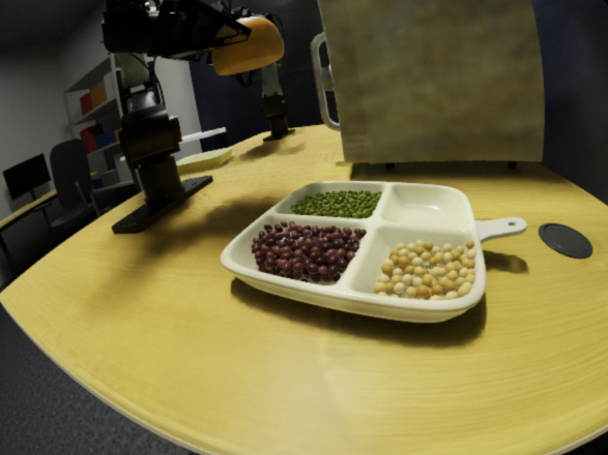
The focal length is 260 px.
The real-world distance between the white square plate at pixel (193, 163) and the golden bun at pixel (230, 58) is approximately 0.384 m.
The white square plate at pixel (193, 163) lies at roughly 0.544 m from the camera.
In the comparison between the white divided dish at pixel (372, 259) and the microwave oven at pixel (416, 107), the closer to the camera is the white divided dish.
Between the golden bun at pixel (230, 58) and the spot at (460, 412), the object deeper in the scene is the golden bun at pixel (230, 58).
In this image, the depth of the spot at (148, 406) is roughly 0.087 m.
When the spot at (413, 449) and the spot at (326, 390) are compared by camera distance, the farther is the spot at (326, 390).
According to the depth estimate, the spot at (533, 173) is 0.282 m from the camera.
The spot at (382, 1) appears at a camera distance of 0.218 m.
